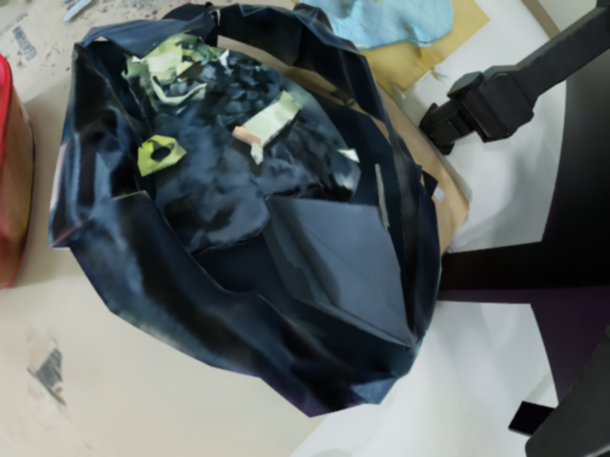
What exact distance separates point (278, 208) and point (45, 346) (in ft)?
0.834

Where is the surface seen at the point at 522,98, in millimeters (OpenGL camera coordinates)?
(237, 141, -229)

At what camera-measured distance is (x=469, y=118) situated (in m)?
0.316

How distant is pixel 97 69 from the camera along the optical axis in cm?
15.3

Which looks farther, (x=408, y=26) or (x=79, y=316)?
(x=408, y=26)

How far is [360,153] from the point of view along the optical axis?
0.900ft

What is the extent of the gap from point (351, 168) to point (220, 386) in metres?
0.224

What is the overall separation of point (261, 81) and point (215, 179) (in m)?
0.099

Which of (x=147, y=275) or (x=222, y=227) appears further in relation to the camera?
(x=222, y=227)

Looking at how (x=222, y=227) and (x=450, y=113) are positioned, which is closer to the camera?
(x=222, y=227)

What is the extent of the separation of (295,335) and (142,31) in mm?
246

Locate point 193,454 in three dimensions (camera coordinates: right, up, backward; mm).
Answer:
(-108, -220, -206)

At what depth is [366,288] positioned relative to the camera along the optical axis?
0.171 meters

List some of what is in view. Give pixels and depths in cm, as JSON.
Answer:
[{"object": "angular box", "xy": [308, 244], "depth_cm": 16.0}, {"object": "black garbage bag", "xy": [185, 67], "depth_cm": 19.4}]

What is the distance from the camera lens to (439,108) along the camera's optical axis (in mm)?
352

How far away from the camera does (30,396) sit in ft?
0.505

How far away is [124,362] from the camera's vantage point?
20.3 centimetres

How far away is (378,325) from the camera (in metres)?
0.164
